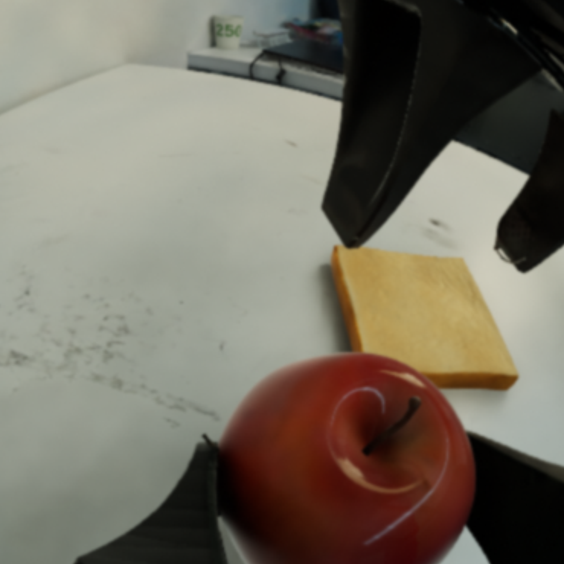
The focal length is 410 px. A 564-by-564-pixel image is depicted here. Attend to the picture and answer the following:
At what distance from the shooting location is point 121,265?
10.69 inches

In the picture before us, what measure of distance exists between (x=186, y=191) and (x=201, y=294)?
133mm

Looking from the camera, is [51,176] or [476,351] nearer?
[476,351]

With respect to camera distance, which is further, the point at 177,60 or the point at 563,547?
the point at 177,60

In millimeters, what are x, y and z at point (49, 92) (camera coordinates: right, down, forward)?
(-379, -339, 568)

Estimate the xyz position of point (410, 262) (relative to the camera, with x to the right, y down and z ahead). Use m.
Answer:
(0.096, -0.015, 0.296)

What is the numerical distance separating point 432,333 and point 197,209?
8.22 inches

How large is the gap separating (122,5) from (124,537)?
865 millimetres

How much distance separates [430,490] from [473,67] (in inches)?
3.52

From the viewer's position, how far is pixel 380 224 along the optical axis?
10.8cm

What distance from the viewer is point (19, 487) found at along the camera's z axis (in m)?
0.15

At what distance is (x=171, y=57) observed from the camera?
845mm

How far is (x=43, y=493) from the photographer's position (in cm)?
15.0

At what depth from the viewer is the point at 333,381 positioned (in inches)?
3.98

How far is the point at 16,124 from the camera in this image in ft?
1.50

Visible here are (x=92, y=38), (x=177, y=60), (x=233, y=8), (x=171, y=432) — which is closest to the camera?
(x=171, y=432)

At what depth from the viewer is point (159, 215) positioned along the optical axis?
0.32m
